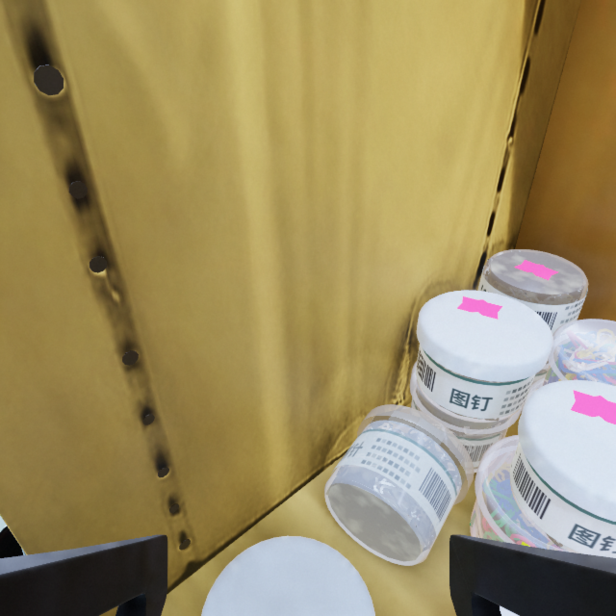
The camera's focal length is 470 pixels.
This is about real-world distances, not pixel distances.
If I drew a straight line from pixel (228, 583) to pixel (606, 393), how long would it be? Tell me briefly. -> Straight line: 6.2 inches.
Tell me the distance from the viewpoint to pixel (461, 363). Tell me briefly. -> It's roughly 7.6 inches from the lens.
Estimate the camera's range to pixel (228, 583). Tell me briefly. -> The camera is 6.3 inches from pixel (228, 583).
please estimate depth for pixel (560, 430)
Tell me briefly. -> I'd estimate 6.5 inches.
